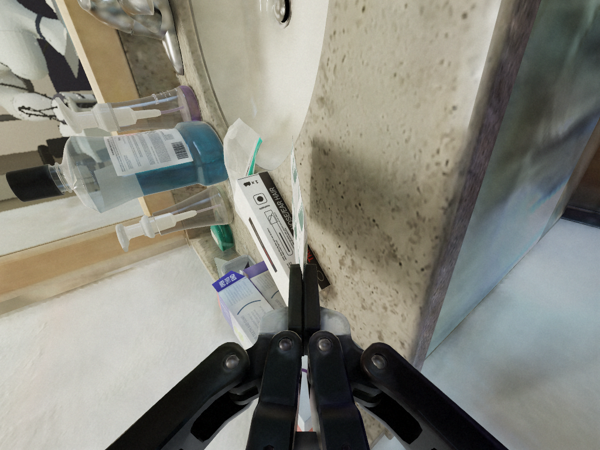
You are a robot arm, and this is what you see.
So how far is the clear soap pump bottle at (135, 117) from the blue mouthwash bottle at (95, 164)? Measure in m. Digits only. 0.130
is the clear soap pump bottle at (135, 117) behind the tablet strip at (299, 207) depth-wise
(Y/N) Y
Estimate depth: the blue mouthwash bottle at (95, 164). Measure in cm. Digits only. 32.4
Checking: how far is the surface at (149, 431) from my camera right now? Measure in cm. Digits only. 6.9
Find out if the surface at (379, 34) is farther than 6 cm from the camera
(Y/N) Y
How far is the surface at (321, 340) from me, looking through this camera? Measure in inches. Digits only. 3.5
